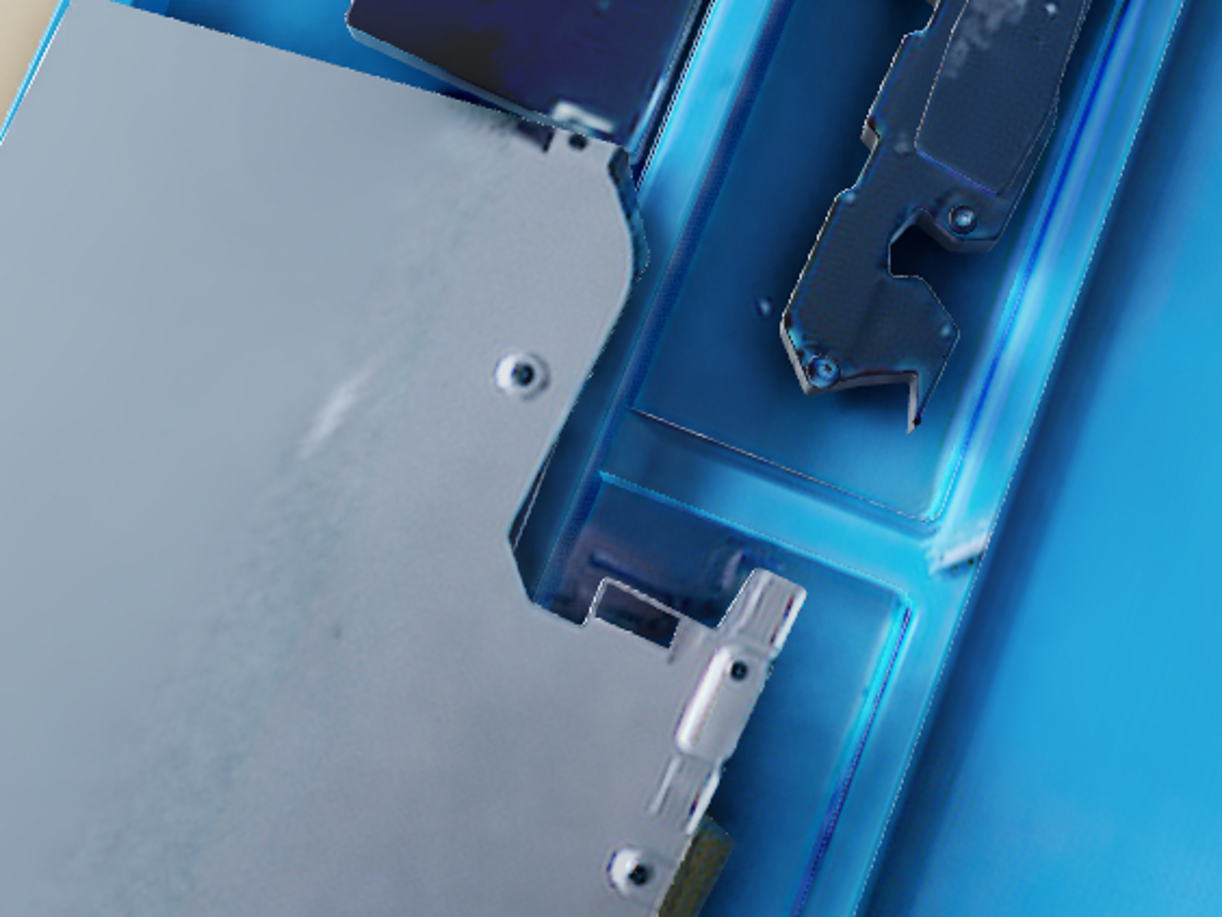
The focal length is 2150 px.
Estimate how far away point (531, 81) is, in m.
0.186
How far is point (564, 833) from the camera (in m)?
0.172
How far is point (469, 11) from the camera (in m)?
0.187
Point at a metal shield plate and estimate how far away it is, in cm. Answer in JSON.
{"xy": [27, 868], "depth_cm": 17.2}
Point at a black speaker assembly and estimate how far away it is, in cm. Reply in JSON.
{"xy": [978, 57], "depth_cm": 18.6}
